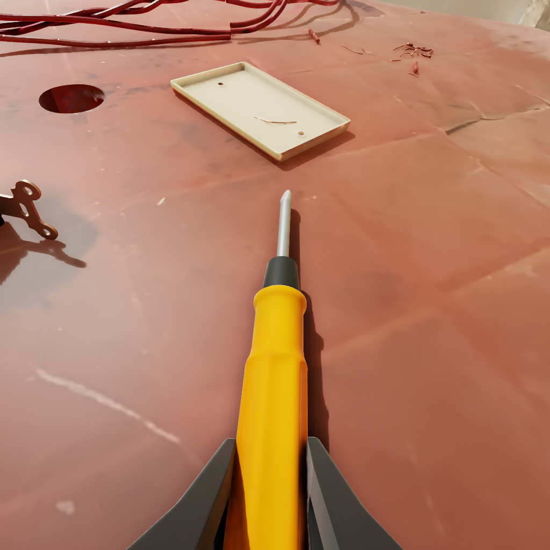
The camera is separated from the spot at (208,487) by 7.6 centimetres.
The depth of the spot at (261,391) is 10.4 centimetres.
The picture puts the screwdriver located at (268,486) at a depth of 8.8 centimetres.
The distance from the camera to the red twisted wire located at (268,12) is 33.9 centimetres.
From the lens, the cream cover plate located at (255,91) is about 26.7 centimetres away.
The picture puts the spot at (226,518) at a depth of 8.9 centimetres.
